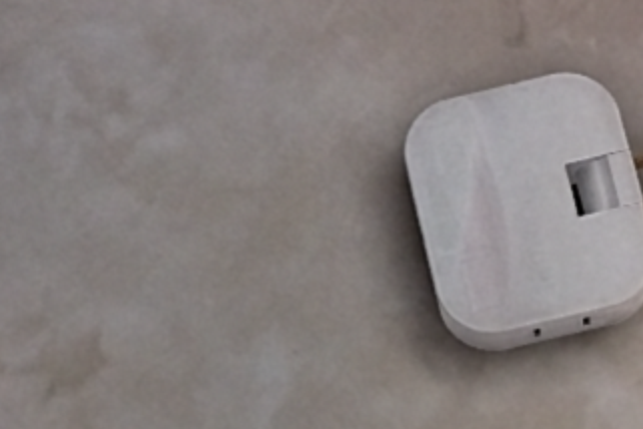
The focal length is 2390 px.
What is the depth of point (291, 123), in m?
0.639
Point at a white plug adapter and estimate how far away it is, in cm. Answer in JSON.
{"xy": [545, 271], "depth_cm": 60.1}
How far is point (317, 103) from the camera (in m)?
0.640
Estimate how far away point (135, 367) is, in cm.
62.3
